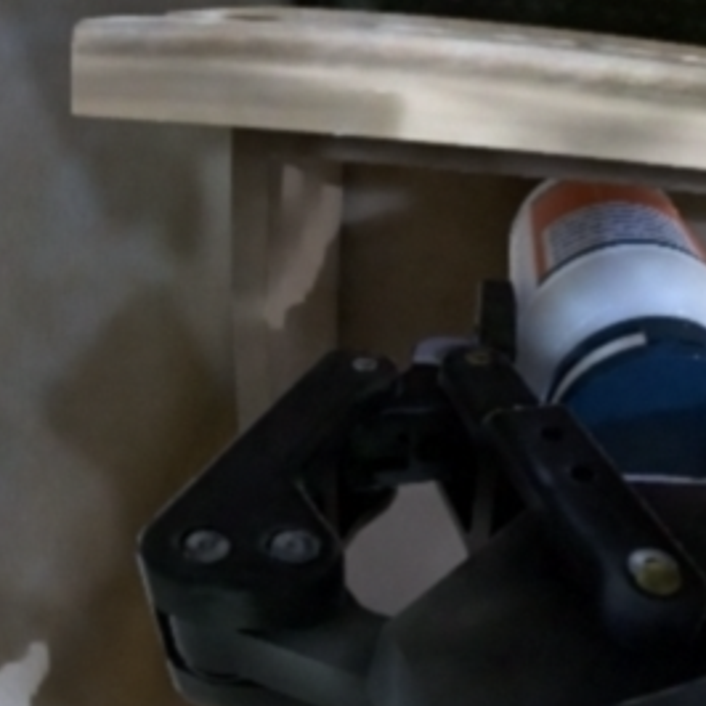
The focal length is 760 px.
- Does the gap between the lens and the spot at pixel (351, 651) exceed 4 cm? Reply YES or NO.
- YES
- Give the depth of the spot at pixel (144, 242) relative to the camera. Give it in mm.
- roughly 428 mm
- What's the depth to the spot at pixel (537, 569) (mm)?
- roughly 84 mm
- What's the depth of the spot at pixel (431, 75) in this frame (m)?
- roughly 0.119 m
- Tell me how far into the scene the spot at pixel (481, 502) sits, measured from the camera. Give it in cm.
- roughly 11.0 cm
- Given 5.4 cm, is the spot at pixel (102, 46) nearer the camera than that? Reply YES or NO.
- NO
